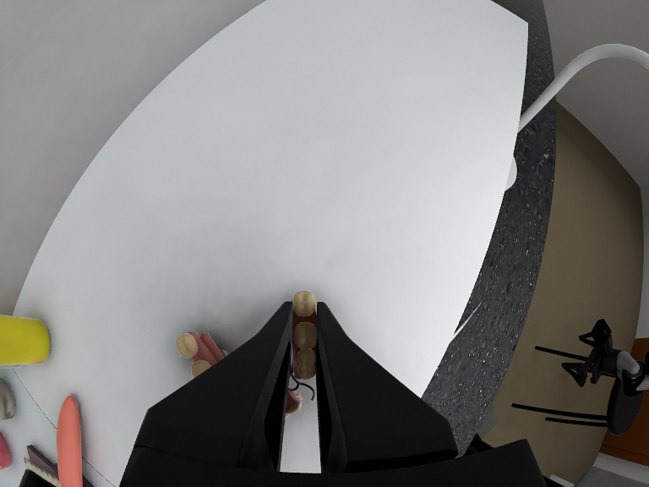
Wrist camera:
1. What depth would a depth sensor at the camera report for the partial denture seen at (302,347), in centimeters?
about 10.3 cm
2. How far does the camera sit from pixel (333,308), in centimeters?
about 12.7 cm
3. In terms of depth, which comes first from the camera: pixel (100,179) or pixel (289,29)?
pixel (100,179)
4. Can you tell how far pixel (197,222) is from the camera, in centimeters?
about 13.4 cm
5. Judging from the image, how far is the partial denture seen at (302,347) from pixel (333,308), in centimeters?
about 2.9 cm
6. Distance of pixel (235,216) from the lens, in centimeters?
about 13.6 cm
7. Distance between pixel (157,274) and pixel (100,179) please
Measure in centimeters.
about 7.9 cm
